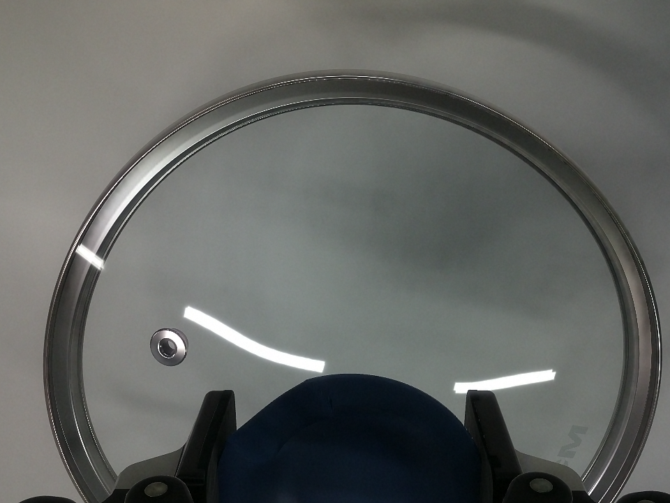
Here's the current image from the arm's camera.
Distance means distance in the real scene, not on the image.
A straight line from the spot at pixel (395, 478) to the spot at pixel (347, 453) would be 1.3 cm long.
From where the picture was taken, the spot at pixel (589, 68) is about 25.6 cm away.
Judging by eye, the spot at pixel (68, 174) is 27.3 cm from the camera.
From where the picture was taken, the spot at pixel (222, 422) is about 17.4 cm away.
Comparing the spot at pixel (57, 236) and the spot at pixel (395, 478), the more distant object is the spot at pixel (57, 236).
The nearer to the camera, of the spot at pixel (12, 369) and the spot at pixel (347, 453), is the spot at pixel (347, 453).
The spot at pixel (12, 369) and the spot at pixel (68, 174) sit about 8.3 cm from each other.
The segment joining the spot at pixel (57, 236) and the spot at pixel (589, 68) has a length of 19.7 cm.
